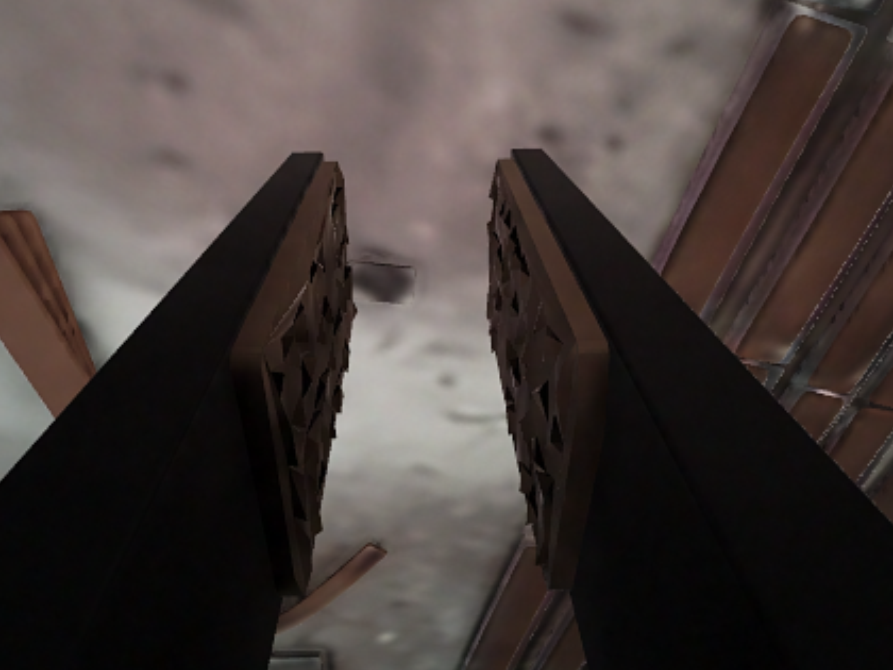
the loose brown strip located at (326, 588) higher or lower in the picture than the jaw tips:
lower
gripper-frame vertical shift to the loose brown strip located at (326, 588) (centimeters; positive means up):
-12
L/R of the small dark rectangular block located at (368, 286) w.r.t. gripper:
left
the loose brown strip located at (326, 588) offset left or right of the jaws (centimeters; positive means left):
3
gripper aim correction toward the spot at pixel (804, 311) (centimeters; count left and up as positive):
[-8, -3]
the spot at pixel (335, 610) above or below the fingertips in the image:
below
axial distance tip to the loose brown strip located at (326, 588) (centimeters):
3
